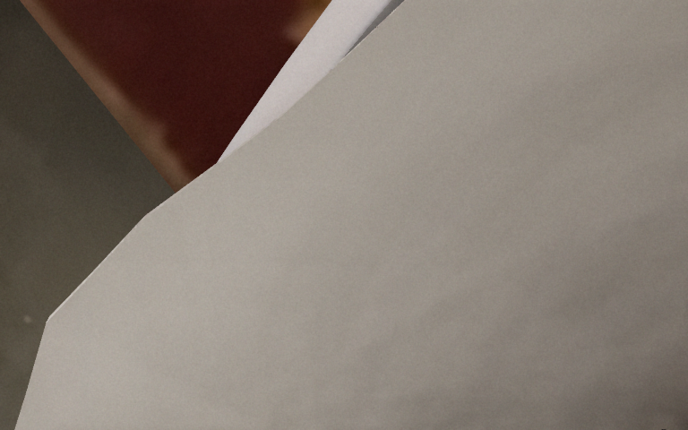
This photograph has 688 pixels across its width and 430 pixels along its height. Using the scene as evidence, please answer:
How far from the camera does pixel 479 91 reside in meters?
0.075

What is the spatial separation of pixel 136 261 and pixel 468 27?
0.142ft

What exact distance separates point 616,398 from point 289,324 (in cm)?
3.9

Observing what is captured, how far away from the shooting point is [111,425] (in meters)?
0.087

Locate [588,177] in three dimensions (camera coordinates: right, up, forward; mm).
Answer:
(26, 4, 78)

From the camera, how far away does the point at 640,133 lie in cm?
7.7

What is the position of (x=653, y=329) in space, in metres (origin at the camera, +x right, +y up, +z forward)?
(0.035, -0.013, 0.083)

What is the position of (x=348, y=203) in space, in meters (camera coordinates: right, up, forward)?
(0.000, 0.001, 0.079)

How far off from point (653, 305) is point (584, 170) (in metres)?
0.018

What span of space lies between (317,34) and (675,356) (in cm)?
5.6

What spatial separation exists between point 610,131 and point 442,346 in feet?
0.098

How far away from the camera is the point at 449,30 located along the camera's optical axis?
0.074m

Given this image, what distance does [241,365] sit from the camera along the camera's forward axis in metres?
0.084

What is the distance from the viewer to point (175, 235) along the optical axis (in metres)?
0.080

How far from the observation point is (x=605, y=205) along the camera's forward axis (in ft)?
0.258

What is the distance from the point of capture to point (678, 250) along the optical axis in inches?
3.15

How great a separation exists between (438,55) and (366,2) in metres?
0.015

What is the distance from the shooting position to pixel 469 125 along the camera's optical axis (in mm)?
76
